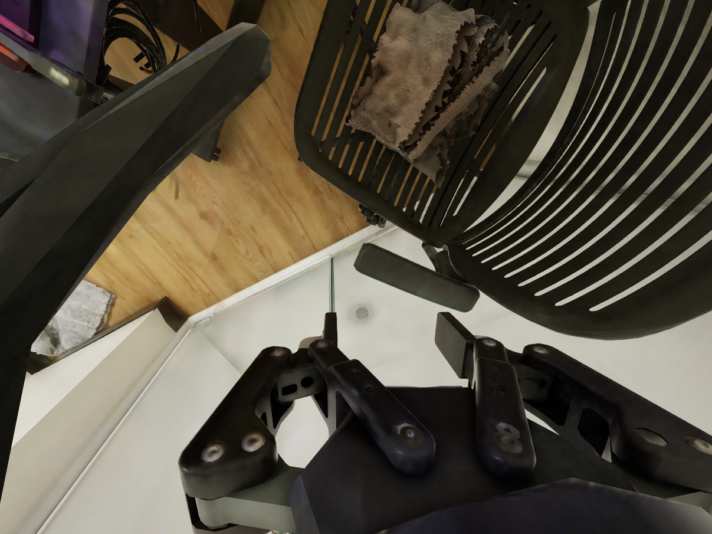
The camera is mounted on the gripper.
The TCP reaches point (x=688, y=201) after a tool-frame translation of 37 cm right, 7 cm up and 16 cm forward.
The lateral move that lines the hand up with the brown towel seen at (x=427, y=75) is 11 cm right.
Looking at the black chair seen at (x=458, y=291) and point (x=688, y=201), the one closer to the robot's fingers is the black chair seen at (x=458, y=291).
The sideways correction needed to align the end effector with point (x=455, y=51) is 14 cm right.
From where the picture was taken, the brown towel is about 40 cm away.
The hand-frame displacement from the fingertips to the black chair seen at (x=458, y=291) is 18 cm right, 7 cm down and 29 cm forward.
